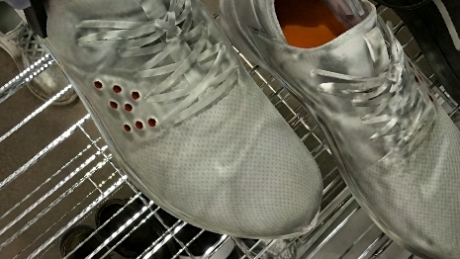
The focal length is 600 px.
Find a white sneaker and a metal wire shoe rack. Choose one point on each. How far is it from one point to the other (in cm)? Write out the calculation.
White sneaker: at (225, 165), depth ≈ 39.5 cm
Metal wire shoe rack: at (322, 223), depth ≈ 123.9 cm
Gap in the image plane ≈ 32.1 cm
Depth gap = 123.9 - 39.5 = 84.4 cm
Total distance = √(gap in the image plane² + depth gap²) = √(32.1² + 84.4²) = 90.3 cm
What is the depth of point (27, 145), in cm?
133.8
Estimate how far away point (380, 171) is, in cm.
45.5
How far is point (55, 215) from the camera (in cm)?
130.9
